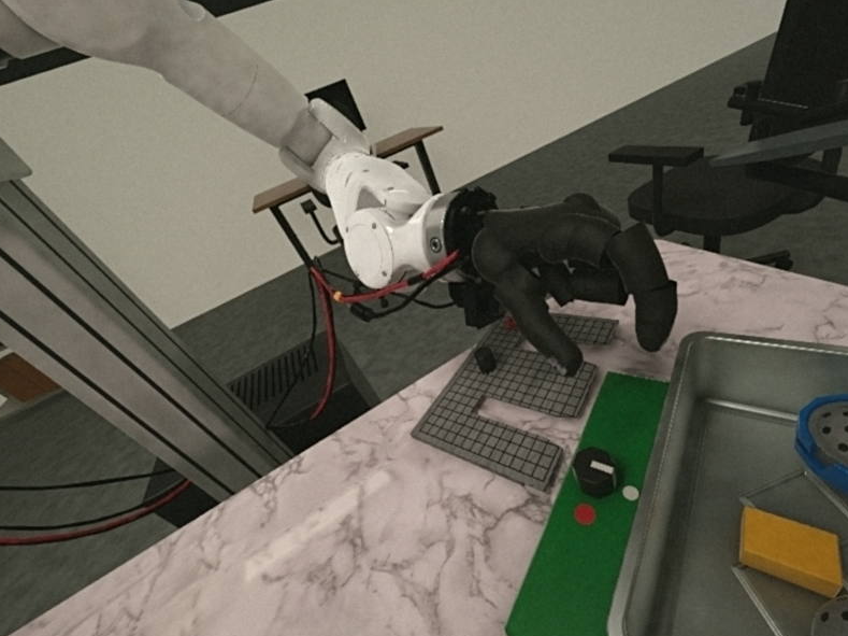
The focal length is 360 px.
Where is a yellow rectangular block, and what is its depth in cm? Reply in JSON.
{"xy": [784, 559], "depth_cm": 20.3}
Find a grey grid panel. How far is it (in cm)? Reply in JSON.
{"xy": [490, 438], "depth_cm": 38.5}
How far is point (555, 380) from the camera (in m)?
0.419
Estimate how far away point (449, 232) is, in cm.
29.0
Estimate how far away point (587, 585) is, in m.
0.244
